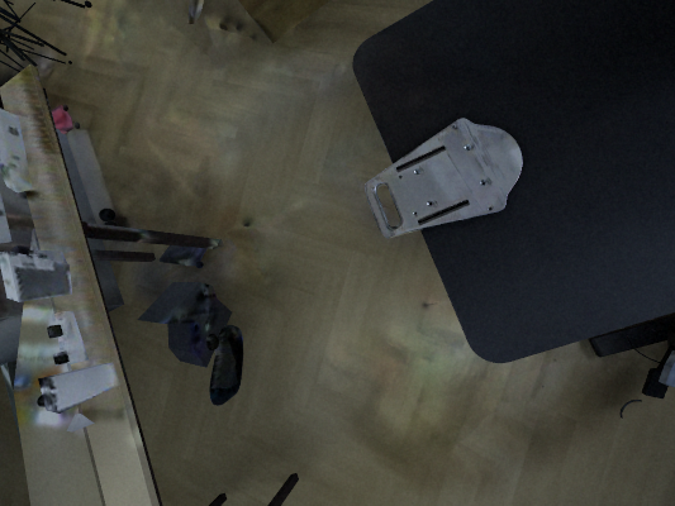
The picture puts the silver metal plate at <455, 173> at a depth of 2.0 ft.
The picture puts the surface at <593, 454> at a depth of 3.8 ft.
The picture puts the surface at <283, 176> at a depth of 5.1 ft.
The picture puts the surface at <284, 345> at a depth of 5.0 ft.
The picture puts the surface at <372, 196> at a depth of 2.2 ft.
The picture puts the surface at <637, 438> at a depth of 3.6 ft.
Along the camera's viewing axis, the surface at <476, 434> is 4.2 ft out.
